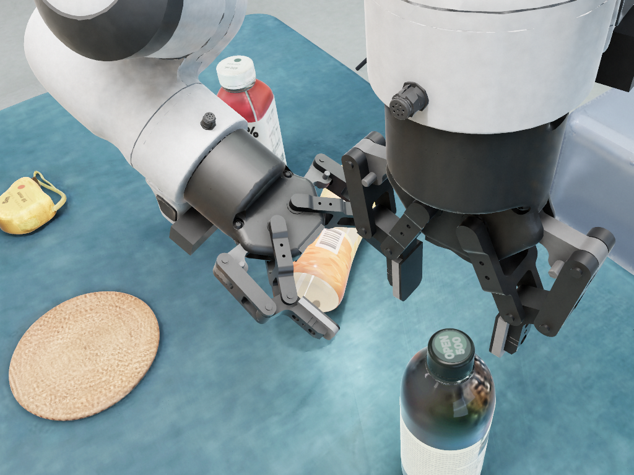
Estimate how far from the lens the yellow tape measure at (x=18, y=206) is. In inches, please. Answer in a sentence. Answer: Its depth is about 30.2 in.
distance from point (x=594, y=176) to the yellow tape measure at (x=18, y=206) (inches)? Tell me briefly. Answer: 29.1 in or so.
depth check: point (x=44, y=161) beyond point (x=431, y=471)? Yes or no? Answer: Yes
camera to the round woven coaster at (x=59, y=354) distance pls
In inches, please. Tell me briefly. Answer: Depth: 25.3 in.
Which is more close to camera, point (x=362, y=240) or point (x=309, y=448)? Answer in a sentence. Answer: Point (x=309, y=448) is closer to the camera.
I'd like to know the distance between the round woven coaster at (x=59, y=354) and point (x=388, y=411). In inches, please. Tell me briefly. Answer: Close to 13.6 in.
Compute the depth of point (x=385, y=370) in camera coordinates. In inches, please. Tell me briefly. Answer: Approximately 23.6 in.
